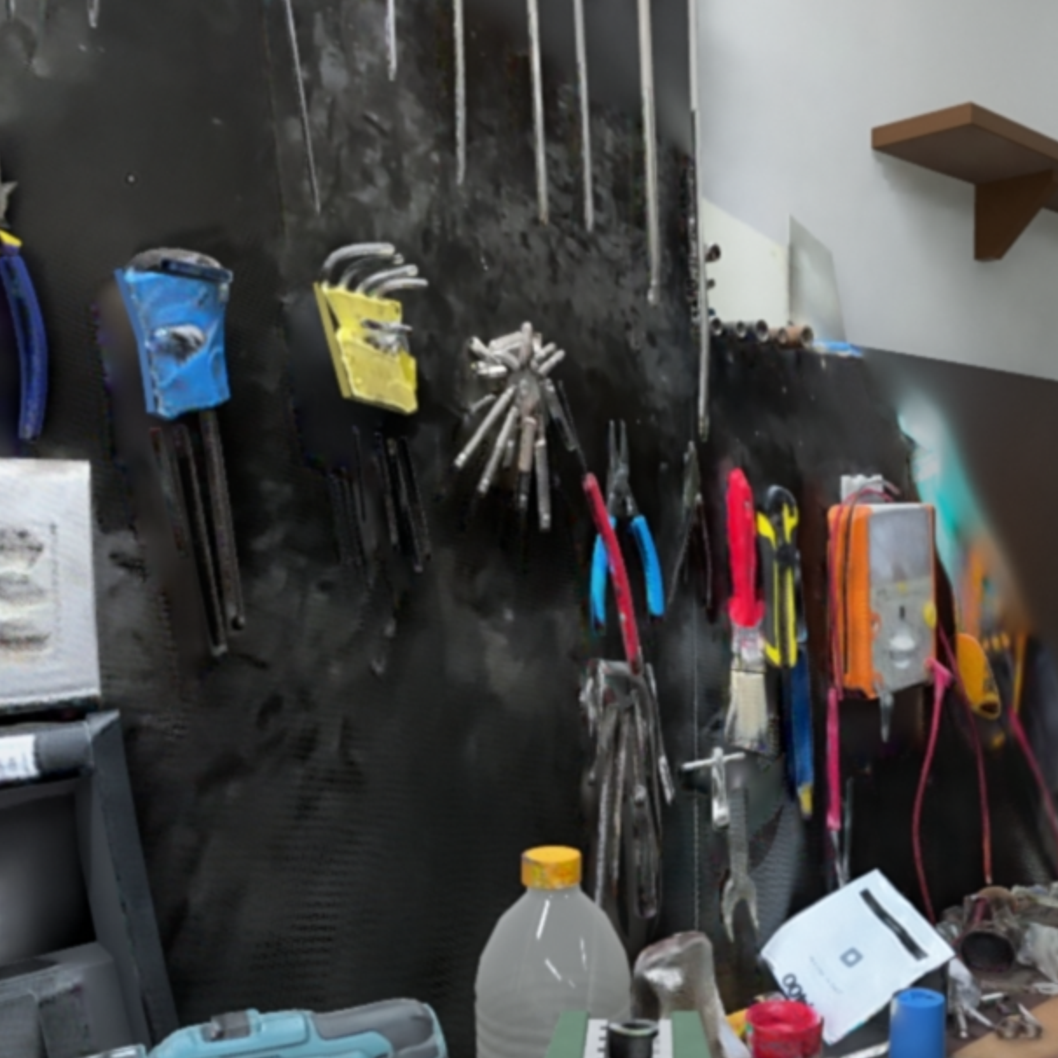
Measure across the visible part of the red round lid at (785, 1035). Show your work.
Physical size ≈ 5.4 cm
Opposite edges: (745, 1035), (821, 1035)
Apparent size = 821 − 745 = 76 px
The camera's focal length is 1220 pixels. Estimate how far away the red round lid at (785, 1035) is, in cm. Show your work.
Distance from the camera = focal length × physical size / apparent size = 1220 × 5.4 / 76 = 86.7 cm
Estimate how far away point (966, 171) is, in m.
1.118
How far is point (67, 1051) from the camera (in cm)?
54.7
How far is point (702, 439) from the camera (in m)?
0.855
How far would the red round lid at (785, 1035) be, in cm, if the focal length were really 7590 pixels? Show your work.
Distance from the camera = focal length × physical size / apparent size = 7590 × 5.4 / 76 = 539.3 cm
